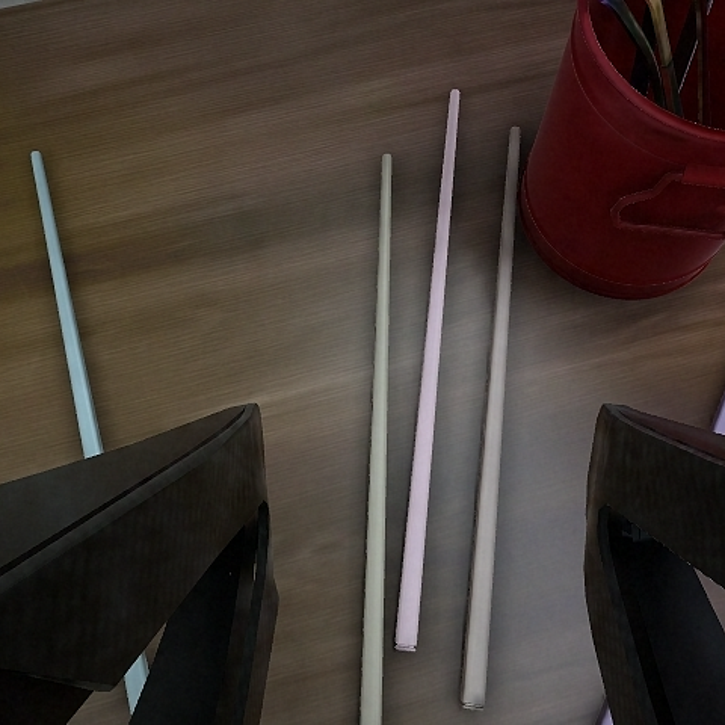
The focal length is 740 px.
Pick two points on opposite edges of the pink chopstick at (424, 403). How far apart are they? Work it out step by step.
Physical size ≈ 23.3 cm
Edge pixels: (405, 650), (450, 92)
Size in the image = sqrt((450 - 405)^2 + (650 - 92)^2) = 560 px
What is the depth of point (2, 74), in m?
0.335
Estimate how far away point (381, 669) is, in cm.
25.5
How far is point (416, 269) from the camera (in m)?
0.309
